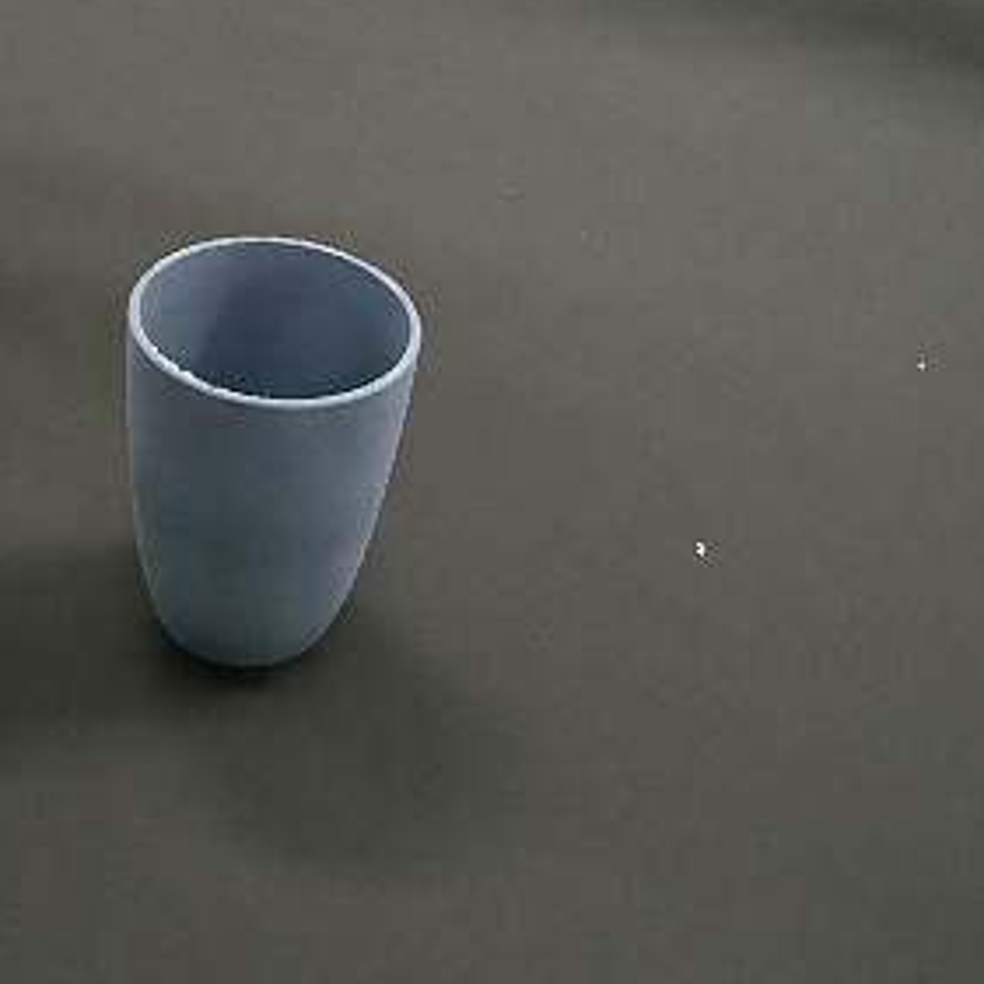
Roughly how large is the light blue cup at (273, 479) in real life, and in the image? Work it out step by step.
Physical span ≈ 12.0 cm
Edges: (273, 238), (273, 661)
Span in the image = 661 - 238 = 423 px
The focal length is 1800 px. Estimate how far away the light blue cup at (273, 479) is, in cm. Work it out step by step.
Depth = focal length × physical span / span in the image = 1800 × 12.0 / 423 = 51.1 cm
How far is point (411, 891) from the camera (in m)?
0.462
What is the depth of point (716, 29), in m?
0.932
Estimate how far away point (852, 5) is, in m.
0.988
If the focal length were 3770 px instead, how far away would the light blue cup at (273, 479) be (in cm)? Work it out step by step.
Depth = focal length × physical span / span in the image = 3770 × 12.0 / 423 = 107.0 cm
